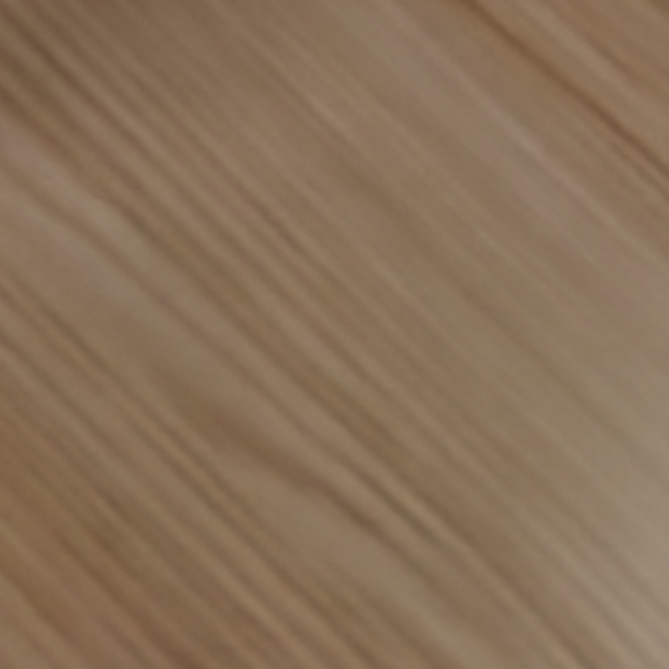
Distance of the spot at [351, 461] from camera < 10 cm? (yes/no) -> No.
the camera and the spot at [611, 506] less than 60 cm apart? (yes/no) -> Yes.
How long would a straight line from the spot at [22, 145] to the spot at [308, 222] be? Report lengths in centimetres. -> Approximately 5.1 cm.
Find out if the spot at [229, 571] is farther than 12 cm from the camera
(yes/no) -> Yes.
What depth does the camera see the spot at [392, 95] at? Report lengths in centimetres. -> Approximately 30.7 cm.
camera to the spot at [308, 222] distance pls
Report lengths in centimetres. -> Approximately 30.1 cm.
